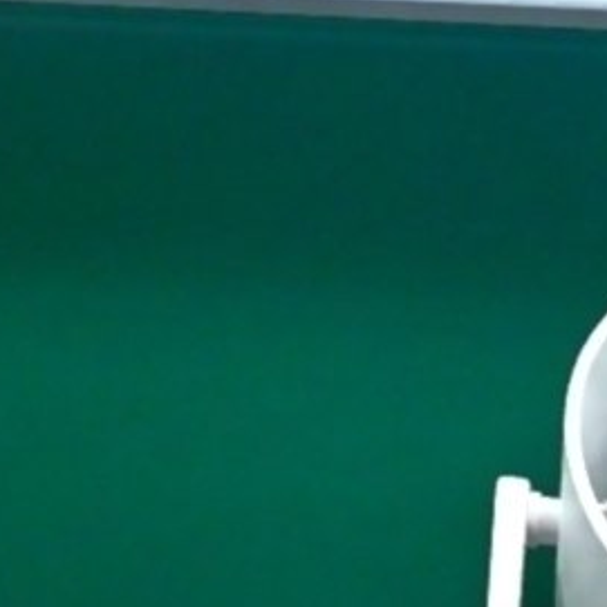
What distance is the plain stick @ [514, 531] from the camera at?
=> 235 millimeters
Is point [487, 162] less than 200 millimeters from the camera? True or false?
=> False
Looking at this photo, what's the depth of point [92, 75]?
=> 382 millimeters
